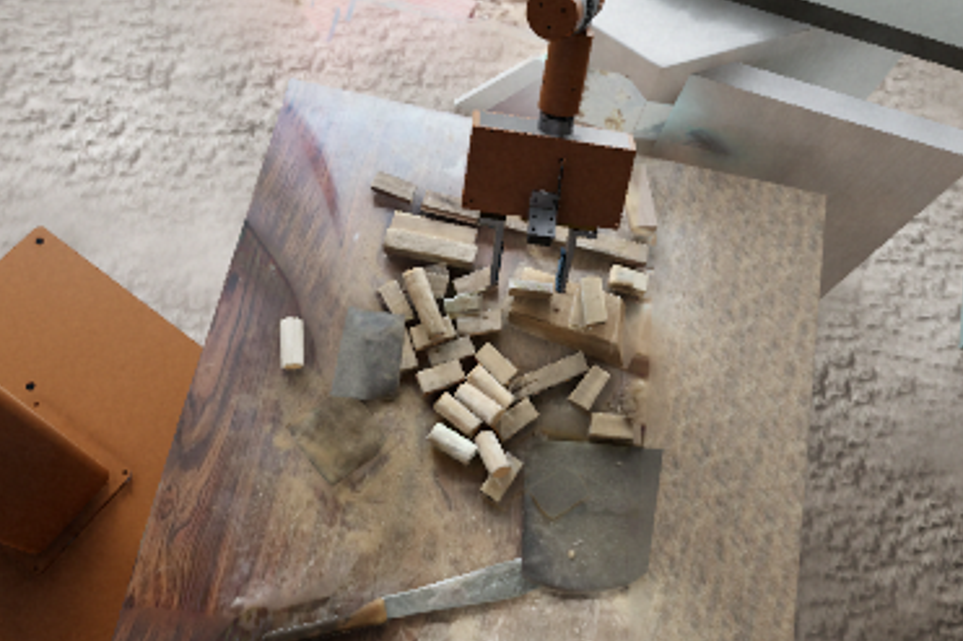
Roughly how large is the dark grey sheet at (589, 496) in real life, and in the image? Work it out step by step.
Physical size: about 15.0 cm
Opposite edges: (580, 591), (595, 444)
Apparent size = sqrt((595 - 580)^2 + (591 - 444)^2) = 148 px
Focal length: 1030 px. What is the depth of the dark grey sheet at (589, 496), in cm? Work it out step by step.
Depth = focal length * physical size / apparent size = 1030 * 15.0 / 148 = 104.4 cm
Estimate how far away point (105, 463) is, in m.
1.425
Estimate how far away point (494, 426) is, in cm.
106.5
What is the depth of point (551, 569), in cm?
103.2
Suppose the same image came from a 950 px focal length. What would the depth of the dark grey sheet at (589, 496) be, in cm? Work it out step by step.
Depth = focal length * physical size / apparent size = 950 * 15.0 / 148 = 96.3 cm
